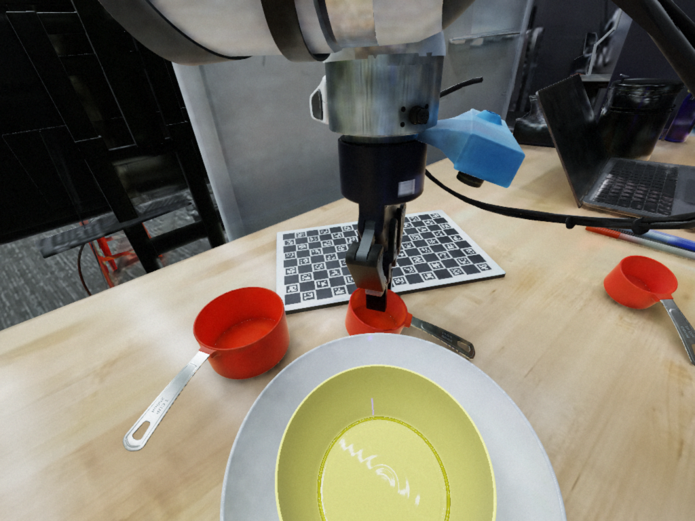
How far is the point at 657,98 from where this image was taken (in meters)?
0.652

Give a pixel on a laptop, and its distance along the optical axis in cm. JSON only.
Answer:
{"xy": [593, 171], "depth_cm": 63.4}

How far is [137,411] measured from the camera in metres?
0.281

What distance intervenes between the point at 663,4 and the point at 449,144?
5.06 inches

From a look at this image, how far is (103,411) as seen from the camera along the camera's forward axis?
283 mm

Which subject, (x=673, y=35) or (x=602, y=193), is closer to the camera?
(x=673, y=35)

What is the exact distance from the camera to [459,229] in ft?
1.652

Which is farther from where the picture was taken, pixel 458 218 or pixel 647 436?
pixel 458 218

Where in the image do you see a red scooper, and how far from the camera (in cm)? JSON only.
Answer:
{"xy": [224, 330], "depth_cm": 35.1}

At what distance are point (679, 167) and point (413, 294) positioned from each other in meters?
0.701

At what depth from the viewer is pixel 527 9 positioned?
1.057 m

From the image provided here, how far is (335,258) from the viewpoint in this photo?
0.454m

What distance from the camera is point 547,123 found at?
52.8cm

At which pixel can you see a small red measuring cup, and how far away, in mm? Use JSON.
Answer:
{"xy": [647, 290], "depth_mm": 360}

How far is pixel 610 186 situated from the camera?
1.934 ft

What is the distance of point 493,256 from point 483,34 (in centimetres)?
90.0

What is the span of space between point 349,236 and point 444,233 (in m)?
0.154

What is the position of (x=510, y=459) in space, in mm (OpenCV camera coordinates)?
(97, 119, 183)

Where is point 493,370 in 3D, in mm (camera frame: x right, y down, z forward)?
(140, 105, 295)

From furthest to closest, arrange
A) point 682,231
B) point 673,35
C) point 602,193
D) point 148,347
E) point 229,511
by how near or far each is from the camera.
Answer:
point 602,193 > point 682,231 > point 148,347 > point 229,511 > point 673,35
